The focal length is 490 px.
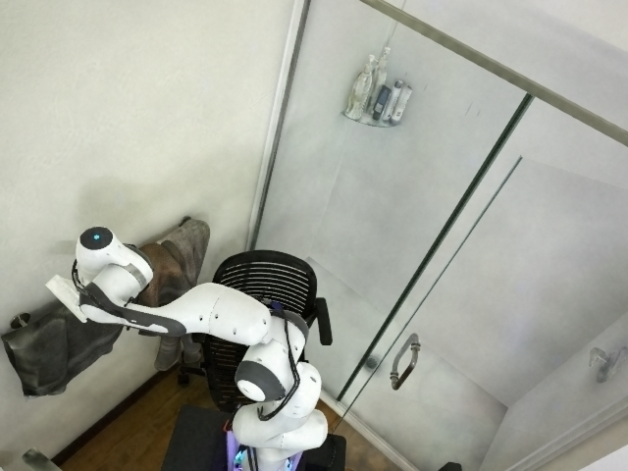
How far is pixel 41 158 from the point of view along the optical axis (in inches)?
43.80

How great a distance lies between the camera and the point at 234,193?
6.371 ft

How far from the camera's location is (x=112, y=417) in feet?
7.438

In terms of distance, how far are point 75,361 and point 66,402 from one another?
0.423m

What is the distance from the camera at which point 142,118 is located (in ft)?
4.239

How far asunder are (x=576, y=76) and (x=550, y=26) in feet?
0.675

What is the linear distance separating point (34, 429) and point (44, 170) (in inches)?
45.59

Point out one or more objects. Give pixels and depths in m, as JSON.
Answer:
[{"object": "large grey towel", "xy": [57, 339], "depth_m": 1.393}, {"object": "black chair", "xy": [273, 256], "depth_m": 2.062}]

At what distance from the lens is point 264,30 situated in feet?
4.867

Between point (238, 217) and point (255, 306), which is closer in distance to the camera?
point (255, 306)

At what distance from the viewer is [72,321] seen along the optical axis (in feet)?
4.707

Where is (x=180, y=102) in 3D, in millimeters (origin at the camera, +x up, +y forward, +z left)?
(375, 1372, 378)

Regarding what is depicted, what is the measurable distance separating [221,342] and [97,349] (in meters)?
0.652

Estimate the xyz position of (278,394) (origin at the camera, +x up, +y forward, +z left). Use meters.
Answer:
(-0.340, 1.036, 0.076)

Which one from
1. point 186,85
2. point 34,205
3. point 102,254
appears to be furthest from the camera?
point 186,85

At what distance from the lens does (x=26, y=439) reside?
179.0 centimetres

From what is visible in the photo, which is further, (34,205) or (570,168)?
(570,168)

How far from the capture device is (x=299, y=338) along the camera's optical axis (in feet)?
3.597
